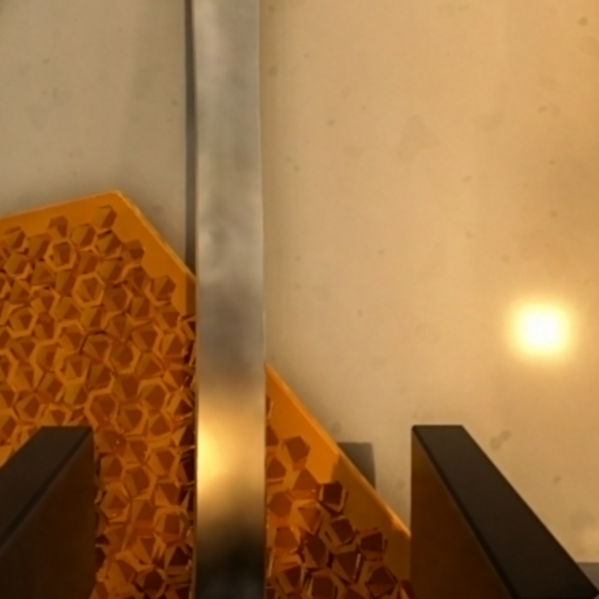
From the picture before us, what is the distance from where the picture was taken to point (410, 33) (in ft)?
0.45

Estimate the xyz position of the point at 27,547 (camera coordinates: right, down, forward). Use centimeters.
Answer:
(-2.6, 2.3, 6.4)

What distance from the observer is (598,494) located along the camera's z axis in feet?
0.40

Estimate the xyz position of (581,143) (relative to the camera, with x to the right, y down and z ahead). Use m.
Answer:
(0.058, -0.033, 0.131)

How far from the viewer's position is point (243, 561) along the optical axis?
9.0 cm

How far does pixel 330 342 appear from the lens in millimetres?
131

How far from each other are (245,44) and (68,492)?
8.5 centimetres

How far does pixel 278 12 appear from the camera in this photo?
0.467 ft

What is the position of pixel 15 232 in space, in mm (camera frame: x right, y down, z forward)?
(-62, -16, 136)

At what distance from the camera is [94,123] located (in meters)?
0.14

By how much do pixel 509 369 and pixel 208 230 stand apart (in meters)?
0.07

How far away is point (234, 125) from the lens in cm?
11.1

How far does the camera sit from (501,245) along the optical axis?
13.0 cm

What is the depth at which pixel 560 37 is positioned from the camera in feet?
0.44
